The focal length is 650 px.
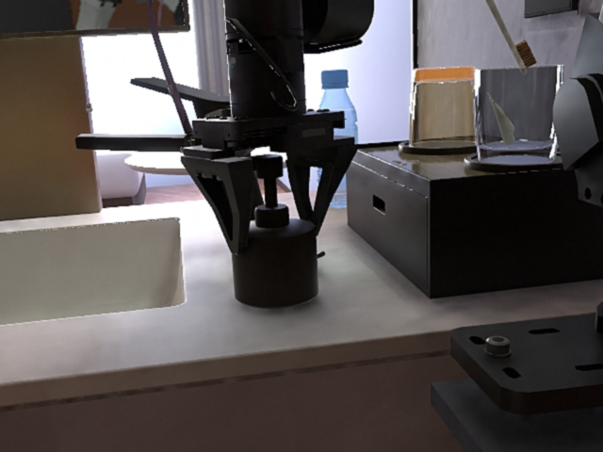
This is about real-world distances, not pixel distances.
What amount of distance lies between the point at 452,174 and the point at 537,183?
0.218 feet

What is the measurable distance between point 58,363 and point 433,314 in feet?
0.867

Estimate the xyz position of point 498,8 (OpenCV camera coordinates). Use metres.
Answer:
(0.220, -0.244, 0.735)

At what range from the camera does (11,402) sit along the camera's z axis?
1.324 ft

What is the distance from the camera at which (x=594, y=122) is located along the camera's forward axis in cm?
28.0

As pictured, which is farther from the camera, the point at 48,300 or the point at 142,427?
the point at 48,300

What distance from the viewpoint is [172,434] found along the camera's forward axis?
16.95 inches

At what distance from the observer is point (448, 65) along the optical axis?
0.878m

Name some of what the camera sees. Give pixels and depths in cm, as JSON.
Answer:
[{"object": "black faucet", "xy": [110, 142], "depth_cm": 62.7}, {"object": "white toothbrush", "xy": [523, 56], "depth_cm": 54.3}, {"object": "black soap dispenser", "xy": [286, 271], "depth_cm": 49.1}, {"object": "round coaster", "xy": [404, 148], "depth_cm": 68.1}]

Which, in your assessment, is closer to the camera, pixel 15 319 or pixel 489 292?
pixel 489 292

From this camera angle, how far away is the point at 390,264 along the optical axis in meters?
0.608

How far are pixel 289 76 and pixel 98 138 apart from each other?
246 millimetres

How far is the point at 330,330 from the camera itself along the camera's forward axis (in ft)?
1.513

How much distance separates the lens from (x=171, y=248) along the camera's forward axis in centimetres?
85.7

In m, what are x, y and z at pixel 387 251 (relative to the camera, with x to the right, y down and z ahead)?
(0.080, 0.024, 0.612)

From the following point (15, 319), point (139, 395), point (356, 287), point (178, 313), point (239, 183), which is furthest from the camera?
point (15, 319)

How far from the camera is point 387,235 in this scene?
23.93 inches

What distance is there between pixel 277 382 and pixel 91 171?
0.562 meters
